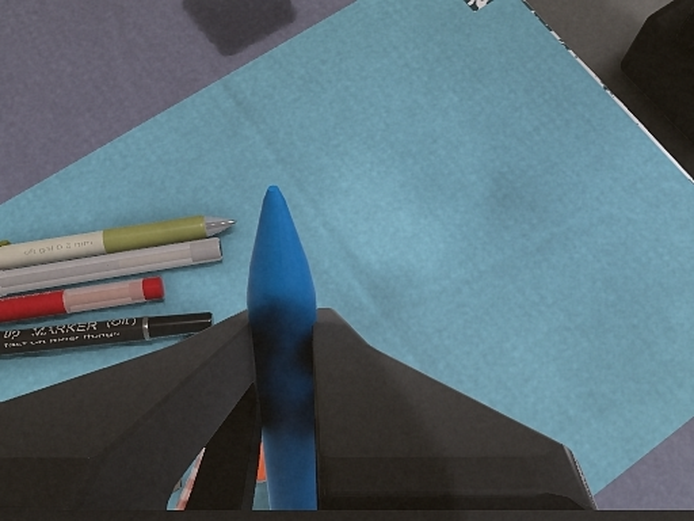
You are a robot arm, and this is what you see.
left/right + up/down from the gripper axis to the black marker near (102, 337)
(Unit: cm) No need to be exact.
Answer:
left: 9 cm, then down: 10 cm
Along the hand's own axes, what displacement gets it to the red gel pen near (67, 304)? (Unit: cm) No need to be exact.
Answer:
left: 11 cm, then down: 9 cm, then forward: 17 cm
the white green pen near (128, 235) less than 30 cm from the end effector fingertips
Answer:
yes
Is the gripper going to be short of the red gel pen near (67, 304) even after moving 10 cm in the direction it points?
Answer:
yes
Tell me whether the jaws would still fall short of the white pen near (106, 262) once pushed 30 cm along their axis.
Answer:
no
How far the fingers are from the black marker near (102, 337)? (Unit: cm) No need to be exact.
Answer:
21 cm
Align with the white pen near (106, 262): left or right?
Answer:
left
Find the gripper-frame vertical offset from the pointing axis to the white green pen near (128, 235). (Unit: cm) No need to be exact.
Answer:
down: 6 cm
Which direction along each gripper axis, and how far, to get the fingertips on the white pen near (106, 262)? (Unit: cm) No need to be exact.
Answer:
left: 10 cm, then down: 7 cm, then forward: 18 cm
